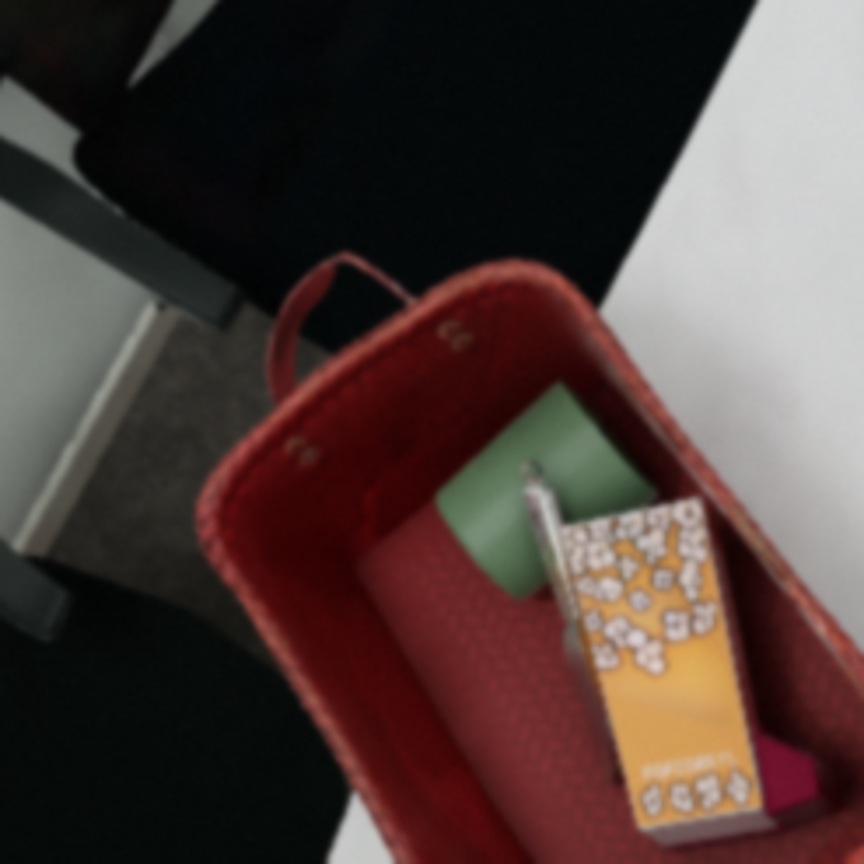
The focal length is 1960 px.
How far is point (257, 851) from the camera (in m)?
1.479
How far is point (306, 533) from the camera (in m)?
1.185
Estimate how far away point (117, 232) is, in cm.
151.5
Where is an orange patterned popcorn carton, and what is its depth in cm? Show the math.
Pixel: (704, 746)
Edges: (636, 511), (708, 839)
Size in pixels = √((708 - 636)² + (839 - 511)²) = 336 px
Real size ≈ 17.7 cm
Depth = focal length · real size / size in pixels = 1960 · 17.7 / 336 = 103.2 cm
